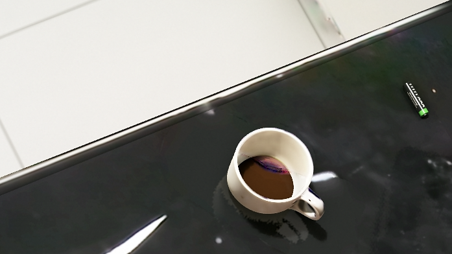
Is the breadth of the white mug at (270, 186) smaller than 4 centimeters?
No
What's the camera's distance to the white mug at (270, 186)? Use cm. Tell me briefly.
Estimated at 194 centimeters.
